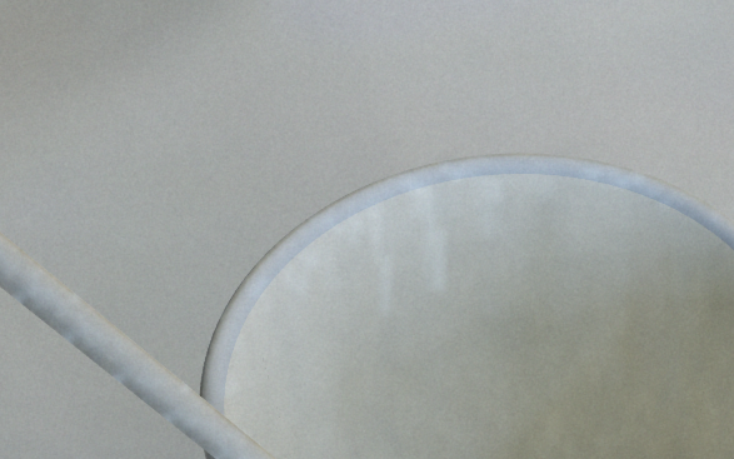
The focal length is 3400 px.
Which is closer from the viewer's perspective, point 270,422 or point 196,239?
point 270,422

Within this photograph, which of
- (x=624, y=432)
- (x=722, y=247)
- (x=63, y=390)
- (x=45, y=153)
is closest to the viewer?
(x=722, y=247)

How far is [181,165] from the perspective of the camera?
0.67 m

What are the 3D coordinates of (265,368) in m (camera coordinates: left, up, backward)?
(0.015, -0.020, -0.501)

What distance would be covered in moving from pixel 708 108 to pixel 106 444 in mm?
141

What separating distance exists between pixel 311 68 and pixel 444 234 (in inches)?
7.04

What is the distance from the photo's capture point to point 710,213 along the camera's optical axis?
1.633 ft

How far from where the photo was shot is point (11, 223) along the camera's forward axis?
2.172 feet

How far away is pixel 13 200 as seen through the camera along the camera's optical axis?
2.186 feet

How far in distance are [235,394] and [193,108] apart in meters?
0.20

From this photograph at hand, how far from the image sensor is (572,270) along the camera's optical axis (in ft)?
1.70

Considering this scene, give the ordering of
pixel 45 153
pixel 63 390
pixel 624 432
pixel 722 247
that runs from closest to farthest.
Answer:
pixel 722 247 < pixel 624 432 < pixel 63 390 < pixel 45 153

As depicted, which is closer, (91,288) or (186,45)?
(91,288)

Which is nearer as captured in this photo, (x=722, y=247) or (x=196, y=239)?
(x=722, y=247)

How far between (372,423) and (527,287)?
0.03 metres

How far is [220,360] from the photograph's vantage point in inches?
19.02

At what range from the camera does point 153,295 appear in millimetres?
647

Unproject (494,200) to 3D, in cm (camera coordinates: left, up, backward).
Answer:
(-1.9, 0.4, -51.0)

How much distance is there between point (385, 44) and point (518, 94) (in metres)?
0.03

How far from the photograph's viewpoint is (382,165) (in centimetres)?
66.7

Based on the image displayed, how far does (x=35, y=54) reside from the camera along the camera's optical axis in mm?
695

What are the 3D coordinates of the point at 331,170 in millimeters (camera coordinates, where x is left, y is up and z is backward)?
(7, 12, -667)

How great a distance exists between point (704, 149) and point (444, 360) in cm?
15.1
